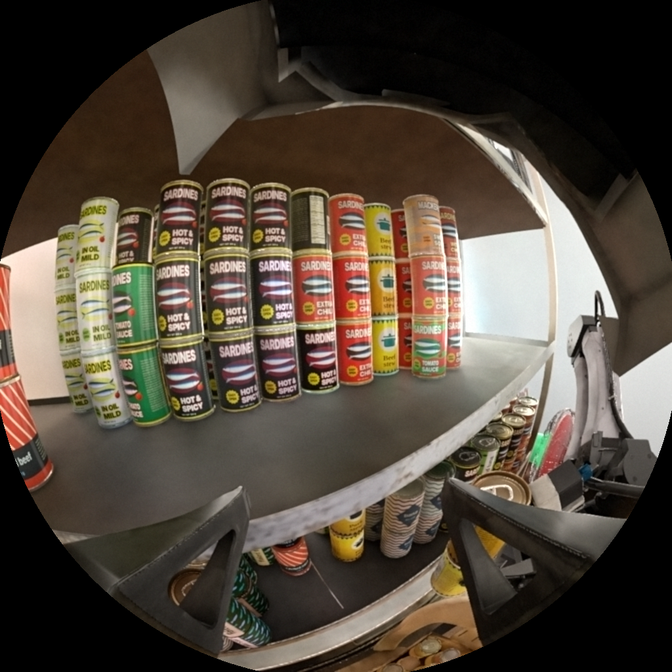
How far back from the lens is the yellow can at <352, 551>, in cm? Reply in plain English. From the viewpoint of this photo, the yellow can at <352, 551> is 26.1 cm away.
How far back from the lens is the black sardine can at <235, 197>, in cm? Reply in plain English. From the viewpoint of this photo, the black sardine can at <235, 197> is 21.1 cm away.
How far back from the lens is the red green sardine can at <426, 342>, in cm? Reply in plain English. From the viewpoint of this photo, the red green sardine can at <426, 342> is 30.9 cm away.
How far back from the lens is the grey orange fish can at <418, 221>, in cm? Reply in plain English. From the viewpoint of this photo, the grey orange fish can at <418, 221> is 28.6 cm away.
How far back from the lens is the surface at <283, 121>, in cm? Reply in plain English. From the viewpoint of this photo, the surface at <283, 121> is 14.8 cm away.
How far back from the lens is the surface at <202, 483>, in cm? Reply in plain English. From the viewpoint of this photo, the surface at <202, 483> is 12.4 cm away.
